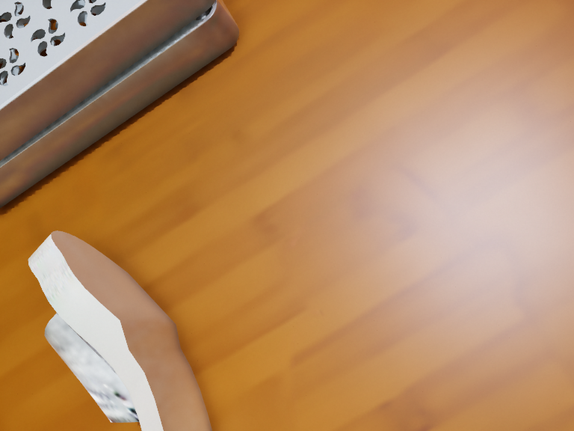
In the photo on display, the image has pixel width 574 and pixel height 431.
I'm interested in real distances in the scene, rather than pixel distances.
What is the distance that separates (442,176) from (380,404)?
0.398 ft

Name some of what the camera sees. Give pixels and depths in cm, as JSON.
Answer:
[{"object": "tray", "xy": [63, 145], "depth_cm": 39.0}, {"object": "sandal", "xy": [112, 305], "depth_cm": 29.9}]

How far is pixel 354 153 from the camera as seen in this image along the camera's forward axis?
0.35m

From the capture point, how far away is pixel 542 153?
317mm

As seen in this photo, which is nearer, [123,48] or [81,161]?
[123,48]

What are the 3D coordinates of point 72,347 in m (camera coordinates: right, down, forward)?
(-0.100, 0.062, 0.293)

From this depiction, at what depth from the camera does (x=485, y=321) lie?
308mm

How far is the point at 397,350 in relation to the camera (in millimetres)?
318

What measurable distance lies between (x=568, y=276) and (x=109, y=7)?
27.1 cm

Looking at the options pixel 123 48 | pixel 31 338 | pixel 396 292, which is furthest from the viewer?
pixel 31 338

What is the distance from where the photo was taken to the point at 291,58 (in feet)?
1.23

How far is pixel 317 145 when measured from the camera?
356mm

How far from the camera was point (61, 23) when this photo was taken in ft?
1.12

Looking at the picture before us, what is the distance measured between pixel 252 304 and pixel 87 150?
0.505 ft

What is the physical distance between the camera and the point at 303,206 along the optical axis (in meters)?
0.35

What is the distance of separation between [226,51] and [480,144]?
164mm

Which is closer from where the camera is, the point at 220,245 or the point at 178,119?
the point at 220,245

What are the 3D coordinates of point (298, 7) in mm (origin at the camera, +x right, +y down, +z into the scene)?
(7, -126, 379)
